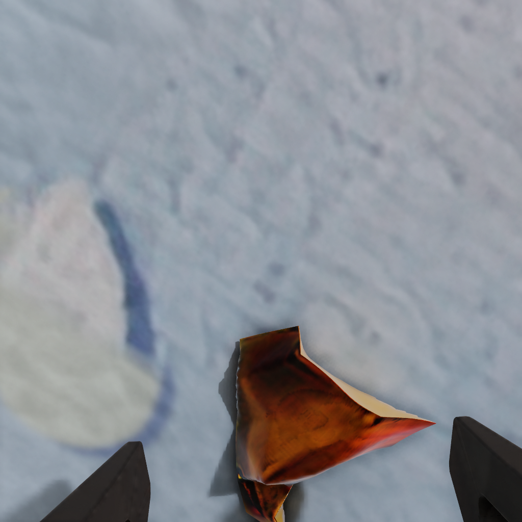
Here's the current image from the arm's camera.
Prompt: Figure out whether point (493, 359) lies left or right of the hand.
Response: Right.

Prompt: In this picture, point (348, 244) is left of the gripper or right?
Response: Right.

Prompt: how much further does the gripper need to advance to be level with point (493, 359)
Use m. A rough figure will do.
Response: 0.04 m.

